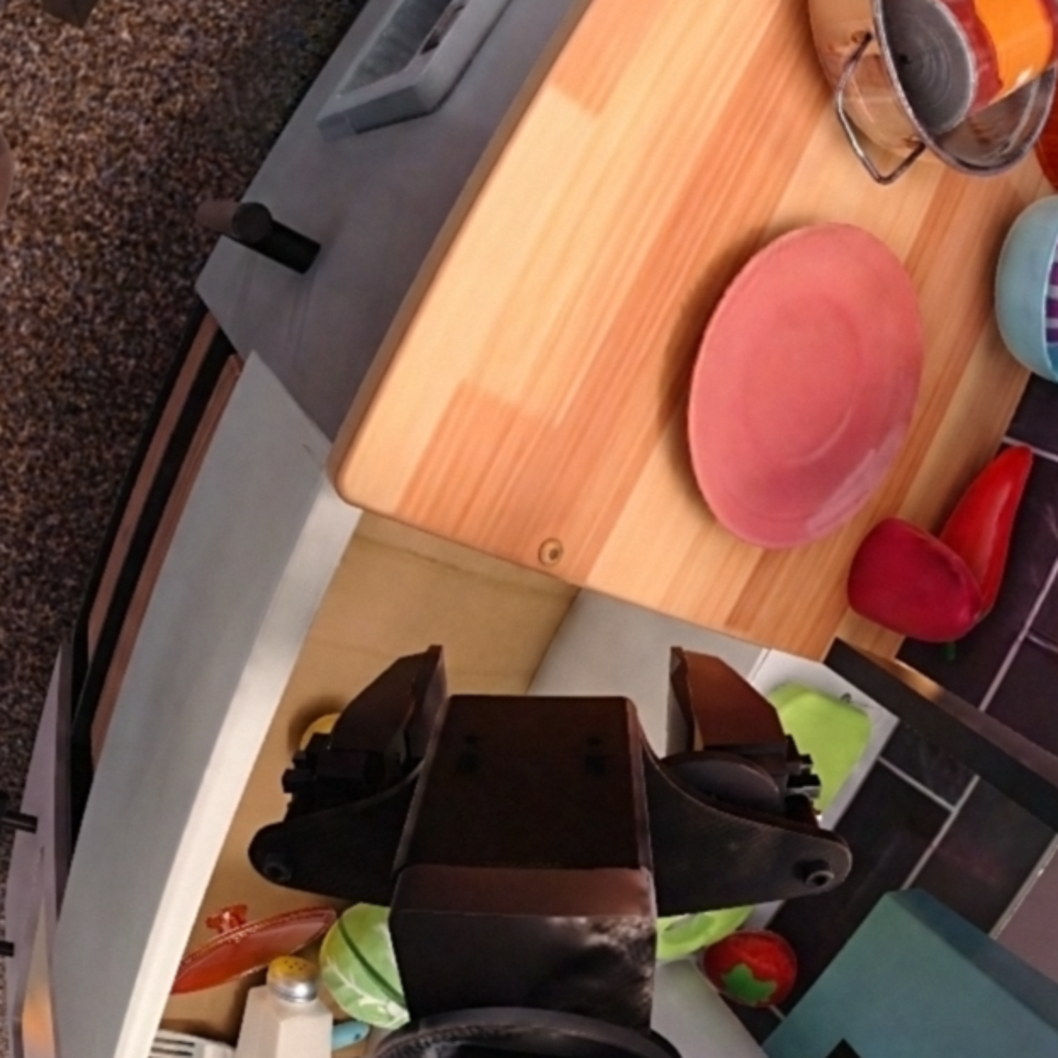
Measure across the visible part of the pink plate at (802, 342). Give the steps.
Real size ≈ 9.7 cm
Opposite edges: (751, 544), (857, 227)
Apparent size = √((857 - 751)² + (544 - 227)²) = 334 px
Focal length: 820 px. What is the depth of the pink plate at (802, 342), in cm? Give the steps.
Distance = focal length × real size / apparent size = 820 × 9.7 / 334 = 23.8 cm
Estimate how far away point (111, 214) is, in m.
0.551
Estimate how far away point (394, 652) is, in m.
0.303
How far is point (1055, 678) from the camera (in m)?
0.263
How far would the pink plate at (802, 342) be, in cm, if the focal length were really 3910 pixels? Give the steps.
Distance = focal length × real size / apparent size = 3910 × 9.7 / 334 = 113.6 cm
